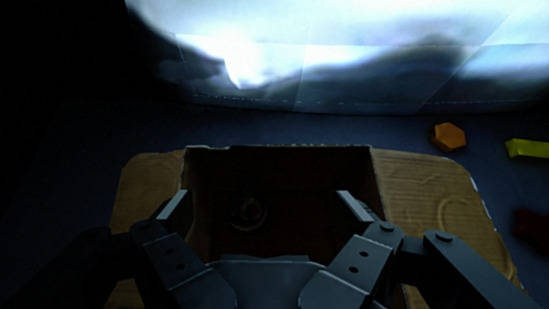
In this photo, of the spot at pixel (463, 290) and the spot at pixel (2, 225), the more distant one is the spot at pixel (2, 225).
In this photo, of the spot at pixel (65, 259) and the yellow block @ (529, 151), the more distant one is the yellow block @ (529, 151).
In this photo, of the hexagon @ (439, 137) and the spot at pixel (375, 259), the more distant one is the hexagon @ (439, 137).
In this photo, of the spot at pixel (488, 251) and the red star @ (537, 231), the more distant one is the red star @ (537, 231).
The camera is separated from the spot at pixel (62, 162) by 38 cm.
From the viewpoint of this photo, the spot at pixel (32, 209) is 34 cm away.
